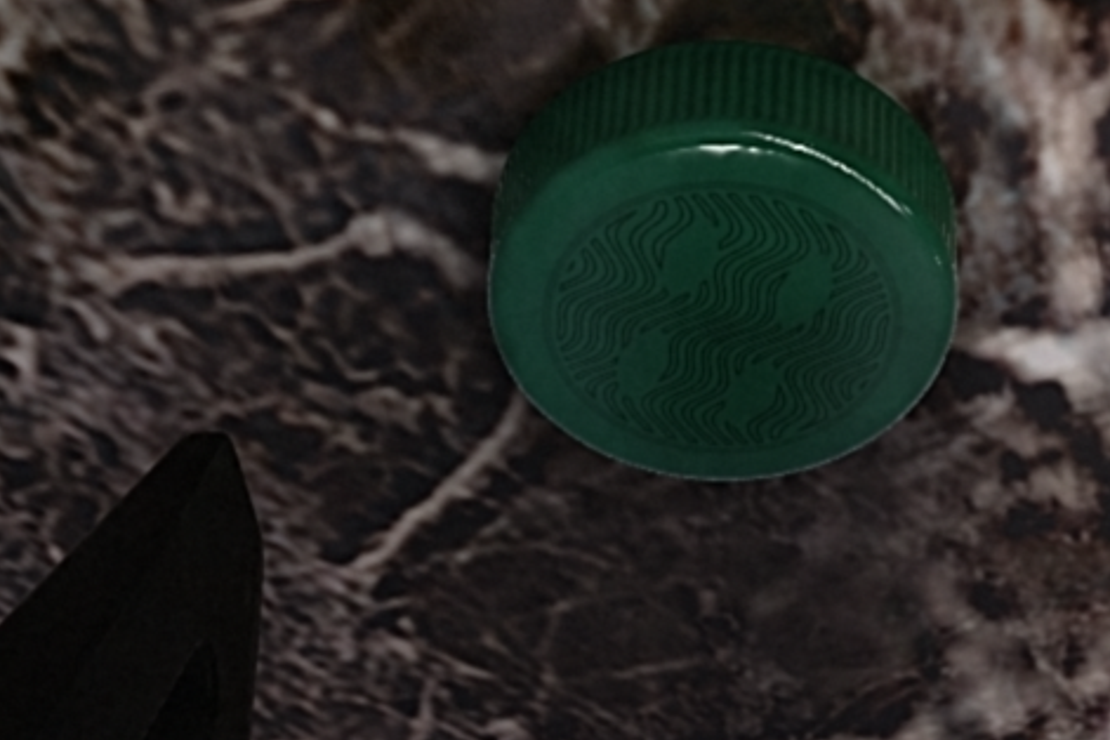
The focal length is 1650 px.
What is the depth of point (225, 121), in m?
0.138
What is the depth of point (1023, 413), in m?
0.160
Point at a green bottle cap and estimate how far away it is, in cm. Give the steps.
Pixel: (653, 246)
Endpoints: (490, 260), (956, 260)
Size in the image = 956 - 490 = 466 px
Actual size ≈ 3.8 cm
Depth = focal length · actual size / size in the image = 1650 · 3.8 / 466 = 13.5 cm
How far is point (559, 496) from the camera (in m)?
0.170
